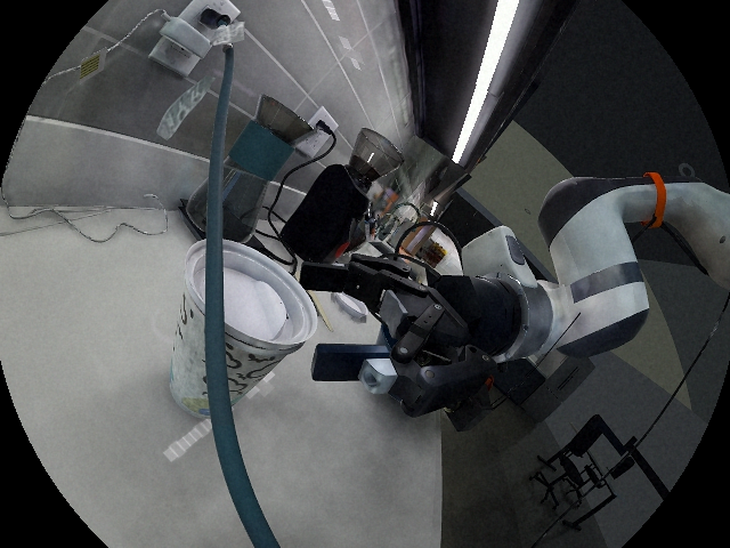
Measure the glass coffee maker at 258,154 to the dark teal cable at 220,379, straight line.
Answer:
33.2 cm
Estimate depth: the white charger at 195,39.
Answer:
15.1 cm
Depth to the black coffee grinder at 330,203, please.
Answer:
56.3 cm
